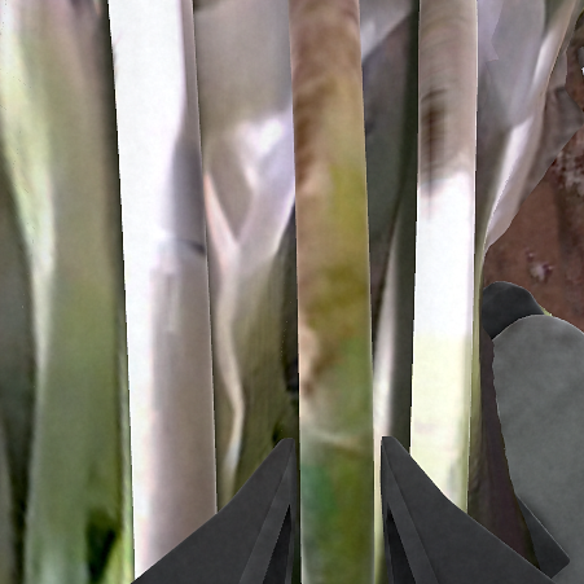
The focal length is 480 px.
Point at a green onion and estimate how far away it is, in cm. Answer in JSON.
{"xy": [442, 62], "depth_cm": 15.5}
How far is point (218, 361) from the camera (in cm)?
12.8
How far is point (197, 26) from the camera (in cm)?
13.6
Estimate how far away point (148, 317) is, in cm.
10.5
